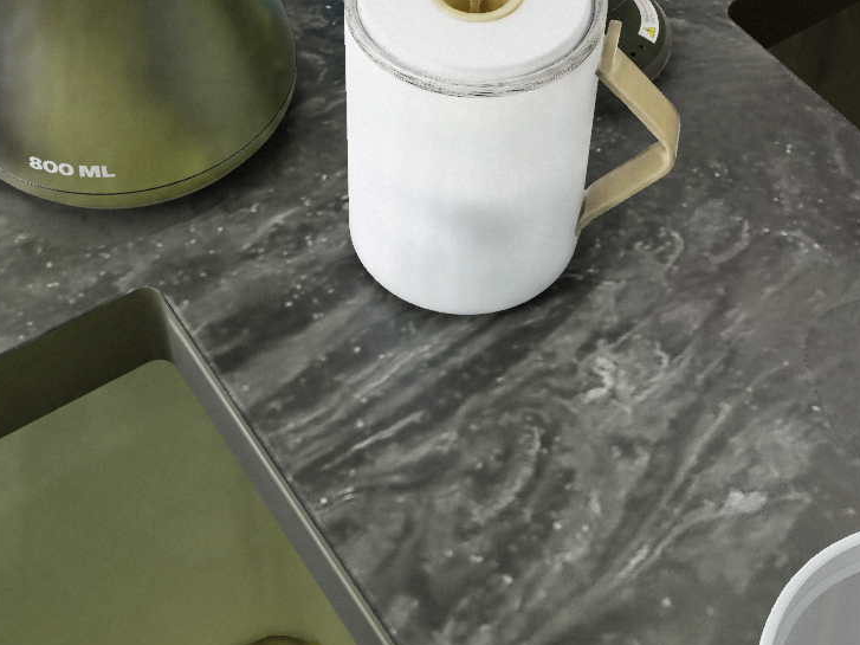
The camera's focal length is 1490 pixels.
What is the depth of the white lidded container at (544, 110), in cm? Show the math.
True size ≈ 12.0 cm
Opposite edges: (346, 115), (674, 107)
Apparent size = √((674 - 346)² + (115 - 107)²) = 328 px
Depth = focal length · true size / apparent size = 1490 · 12.0 / 328 = 54.5 cm
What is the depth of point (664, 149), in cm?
55.9
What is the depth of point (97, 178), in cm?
59.9
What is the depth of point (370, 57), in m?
0.504
